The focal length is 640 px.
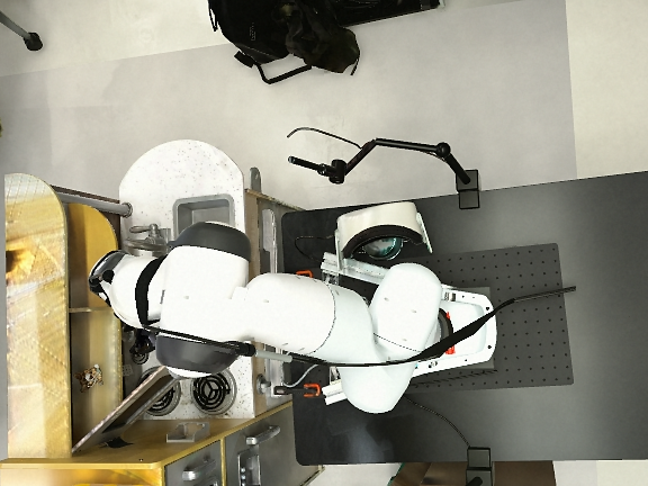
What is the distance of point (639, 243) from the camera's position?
51.82 inches

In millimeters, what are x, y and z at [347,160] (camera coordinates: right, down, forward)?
(83, -294, 2273)

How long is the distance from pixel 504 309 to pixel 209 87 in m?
1.55

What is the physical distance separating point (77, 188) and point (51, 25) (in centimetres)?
70.1

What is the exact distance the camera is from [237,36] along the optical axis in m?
2.13

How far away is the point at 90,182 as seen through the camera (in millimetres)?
2593

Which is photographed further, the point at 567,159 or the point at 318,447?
the point at 567,159

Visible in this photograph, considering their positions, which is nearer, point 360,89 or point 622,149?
point 622,149

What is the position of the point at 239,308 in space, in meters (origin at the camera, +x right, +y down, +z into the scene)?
(-0.113, 0.088, 0.865)

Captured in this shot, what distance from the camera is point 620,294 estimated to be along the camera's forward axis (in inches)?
51.99

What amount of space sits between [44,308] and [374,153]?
122.2cm

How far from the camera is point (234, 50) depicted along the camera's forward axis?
2443 millimetres

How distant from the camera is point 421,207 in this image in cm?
146.6

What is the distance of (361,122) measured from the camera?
7.438 ft

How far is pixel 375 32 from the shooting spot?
2.28 m

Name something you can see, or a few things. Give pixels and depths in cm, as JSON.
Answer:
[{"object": "white vr headset", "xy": [358, 225], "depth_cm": 134.2}, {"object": "black backpack", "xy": [321, 53], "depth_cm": 222.8}, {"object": "microwave door", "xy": [104, 430], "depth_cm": 142.6}]

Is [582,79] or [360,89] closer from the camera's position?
[582,79]

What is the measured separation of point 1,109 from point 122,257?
6.721ft
